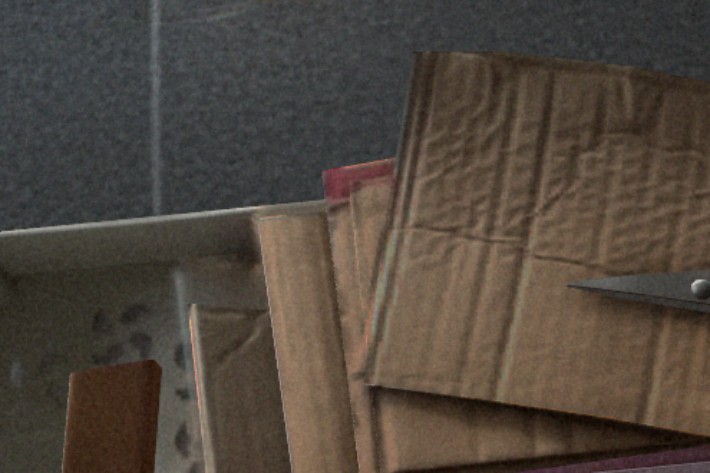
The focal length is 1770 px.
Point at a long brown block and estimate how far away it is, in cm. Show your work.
Location: (119, 396)
Edges: (67, 413), (157, 419)
Size in the image = sqrt((157 - 67)**2 + (419 - 413)**2) = 90 px
Actual size ~ 3.5 cm
Depth = focal length * actual size / size in the image = 1770 * 3.5 / 90 = 68.8 cm
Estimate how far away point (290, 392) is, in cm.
65.4
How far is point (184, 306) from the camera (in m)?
0.72
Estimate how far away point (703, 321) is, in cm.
58.4
